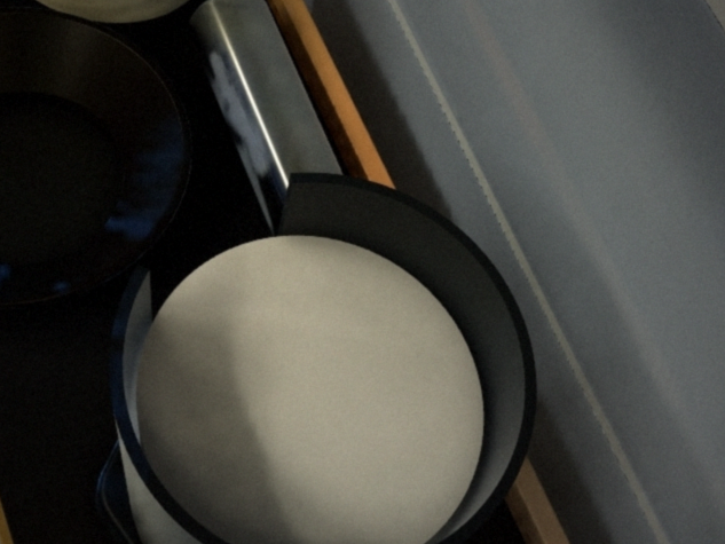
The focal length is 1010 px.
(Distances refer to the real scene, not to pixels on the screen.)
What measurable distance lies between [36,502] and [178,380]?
0.070 m

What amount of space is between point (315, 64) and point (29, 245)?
89mm

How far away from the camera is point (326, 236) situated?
0.620 feet

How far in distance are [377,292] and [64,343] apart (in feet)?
0.290

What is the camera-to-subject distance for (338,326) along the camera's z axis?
7.14 inches

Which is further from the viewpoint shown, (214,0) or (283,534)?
(214,0)

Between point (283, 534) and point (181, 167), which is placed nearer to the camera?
point (283, 534)

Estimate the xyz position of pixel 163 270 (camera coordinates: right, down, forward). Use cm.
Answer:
(-4.9, 0.0, 24.7)

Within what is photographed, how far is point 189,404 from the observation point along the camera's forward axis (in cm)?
17.0

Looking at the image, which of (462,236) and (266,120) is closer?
(462,236)

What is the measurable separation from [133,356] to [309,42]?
13.3cm

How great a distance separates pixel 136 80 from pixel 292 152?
44 millimetres

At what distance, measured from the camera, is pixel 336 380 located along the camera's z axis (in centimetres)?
17.7

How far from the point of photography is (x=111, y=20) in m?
0.265

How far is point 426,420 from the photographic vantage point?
0.177 metres

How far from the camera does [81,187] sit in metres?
0.253

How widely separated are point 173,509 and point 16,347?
0.346ft

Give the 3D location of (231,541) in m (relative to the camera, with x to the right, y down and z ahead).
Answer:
(-0.021, 0.043, 0.162)

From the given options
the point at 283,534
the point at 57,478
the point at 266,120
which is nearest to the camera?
the point at 283,534

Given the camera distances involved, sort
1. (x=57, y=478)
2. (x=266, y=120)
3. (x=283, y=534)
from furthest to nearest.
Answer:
1. (x=266, y=120)
2. (x=57, y=478)
3. (x=283, y=534)

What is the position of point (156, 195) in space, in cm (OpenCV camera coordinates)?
(-4.9, -1.8, 24.0)

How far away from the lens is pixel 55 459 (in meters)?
0.224

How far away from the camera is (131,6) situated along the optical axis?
0.262m
